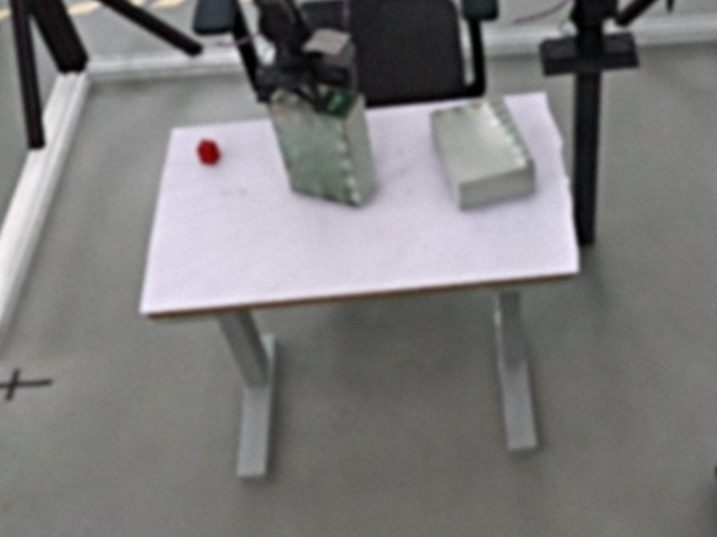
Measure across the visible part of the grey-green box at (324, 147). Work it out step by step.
True size ≈ 17.1 cm
Endpoints: (281, 155), (370, 140)
Size in the image = sqrt((370 - 281)^2 + (155 - 140)^2) = 90 px
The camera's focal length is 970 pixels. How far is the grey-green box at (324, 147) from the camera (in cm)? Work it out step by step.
Depth = focal length * true size / size in the image = 970 * 17.1 / 90 = 184.3 cm
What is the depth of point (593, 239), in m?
2.560
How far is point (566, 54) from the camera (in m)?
2.078
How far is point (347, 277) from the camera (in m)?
1.762
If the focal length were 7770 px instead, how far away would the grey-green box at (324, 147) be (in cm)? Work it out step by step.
Depth = focal length * true size / size in the image = 7770 * 17.1 / 90 = 1476.3 cm
